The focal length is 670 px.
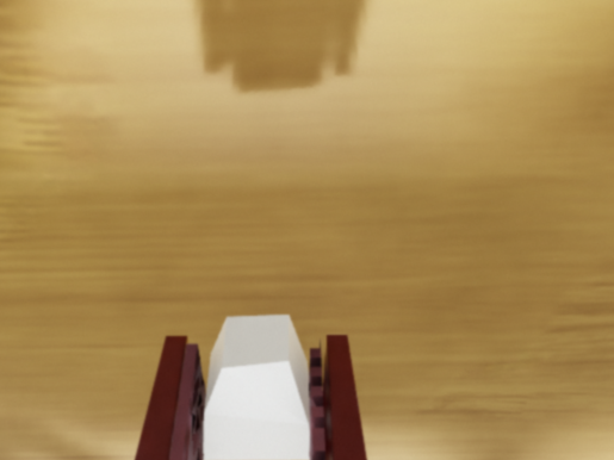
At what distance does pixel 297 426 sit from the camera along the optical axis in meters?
0.120

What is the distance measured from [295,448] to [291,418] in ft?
0.034

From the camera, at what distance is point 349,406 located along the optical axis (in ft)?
0.364

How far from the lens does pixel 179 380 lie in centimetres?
11.4

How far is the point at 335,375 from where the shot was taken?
115 mm

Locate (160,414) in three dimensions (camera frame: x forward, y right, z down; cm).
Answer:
(10.9, -2.4, 3.0)

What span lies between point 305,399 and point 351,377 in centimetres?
1.1

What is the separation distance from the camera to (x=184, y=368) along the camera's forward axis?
11.7cm

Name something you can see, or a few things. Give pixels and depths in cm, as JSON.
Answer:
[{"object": "small white block", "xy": [258, 368], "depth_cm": 11.1}]

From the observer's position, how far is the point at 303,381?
0.398 feet

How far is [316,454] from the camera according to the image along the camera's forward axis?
107 mm

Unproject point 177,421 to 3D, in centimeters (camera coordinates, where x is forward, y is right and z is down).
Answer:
(10.9, -2.1, 3.1)

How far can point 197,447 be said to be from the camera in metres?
0.115
